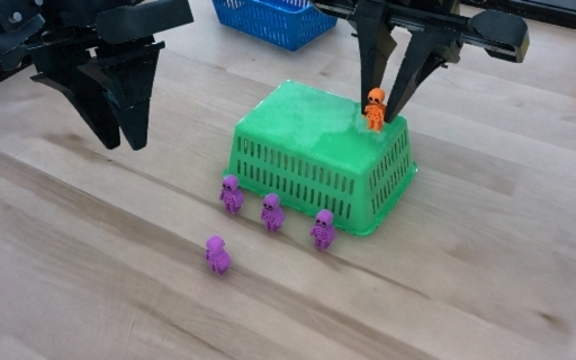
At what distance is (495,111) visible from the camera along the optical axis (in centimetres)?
64.2

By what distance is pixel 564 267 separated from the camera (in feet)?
1.579

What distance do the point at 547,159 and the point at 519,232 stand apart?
0.359ft

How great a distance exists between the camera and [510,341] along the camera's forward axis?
431 millimetres

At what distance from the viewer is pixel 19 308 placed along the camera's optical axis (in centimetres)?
46.2

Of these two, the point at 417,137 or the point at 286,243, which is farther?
the point at 417,137

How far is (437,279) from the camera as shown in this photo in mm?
475

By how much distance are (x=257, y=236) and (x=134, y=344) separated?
0.438 ft

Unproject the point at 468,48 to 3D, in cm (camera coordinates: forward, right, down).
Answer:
(74.2, 21.9, -15.9)

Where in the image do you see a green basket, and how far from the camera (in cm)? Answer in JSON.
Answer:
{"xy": [318, 119], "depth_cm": 53.6}

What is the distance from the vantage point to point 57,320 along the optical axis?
1.487ft

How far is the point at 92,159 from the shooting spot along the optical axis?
1.955ft

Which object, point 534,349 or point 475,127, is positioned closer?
point 534,349

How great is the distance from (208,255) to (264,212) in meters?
0.063

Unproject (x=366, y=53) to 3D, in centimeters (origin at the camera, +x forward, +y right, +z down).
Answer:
(48.0, 6.1, -9.9)

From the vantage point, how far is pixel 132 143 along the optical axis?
45.1 centimetres

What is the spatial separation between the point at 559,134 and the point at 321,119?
254 millimetres

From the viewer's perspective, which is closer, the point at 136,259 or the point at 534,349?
the point at 534,349
